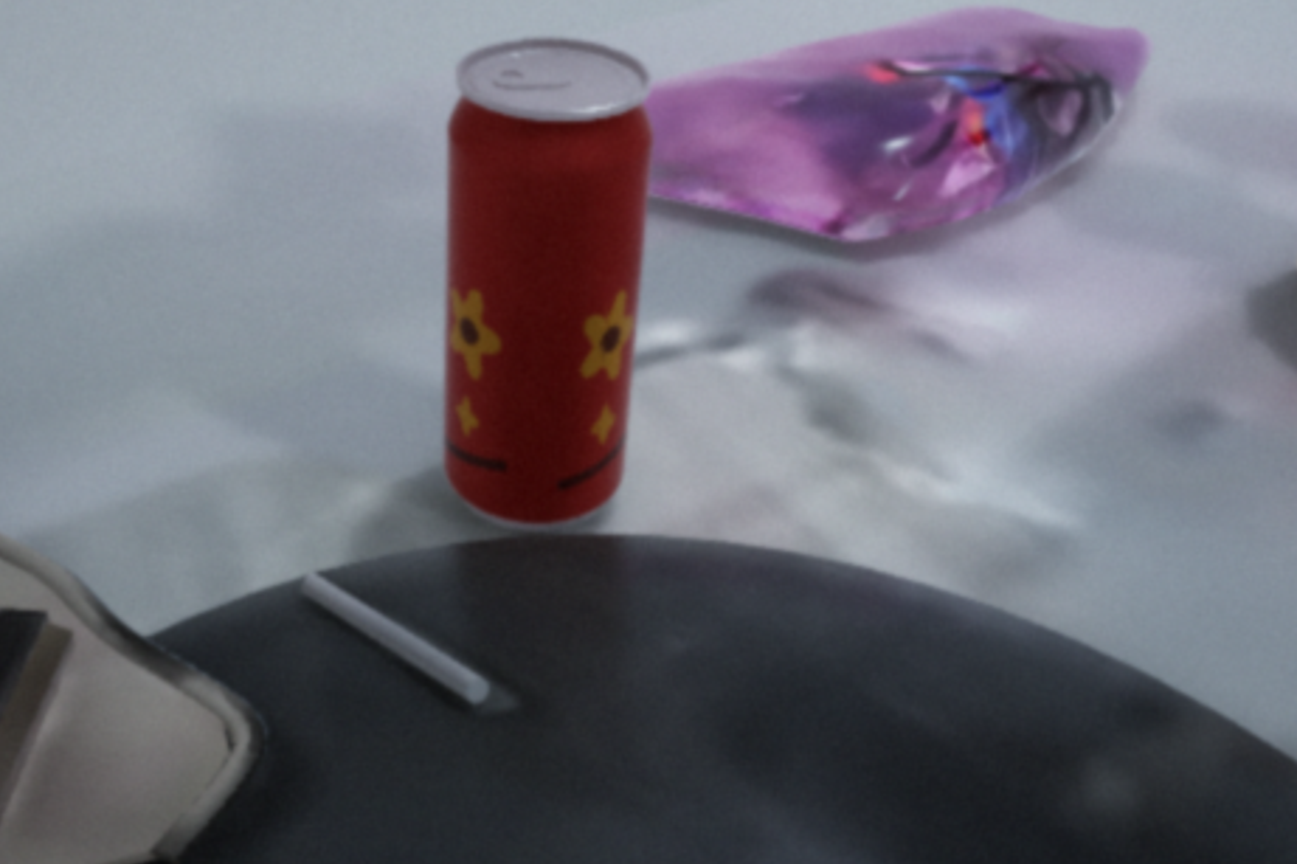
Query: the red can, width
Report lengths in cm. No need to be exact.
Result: 6 cm
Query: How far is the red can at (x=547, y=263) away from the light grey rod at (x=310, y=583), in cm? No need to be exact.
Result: 11 cm
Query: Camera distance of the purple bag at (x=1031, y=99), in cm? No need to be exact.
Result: 67 cm
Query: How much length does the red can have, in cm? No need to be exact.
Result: 15 cm
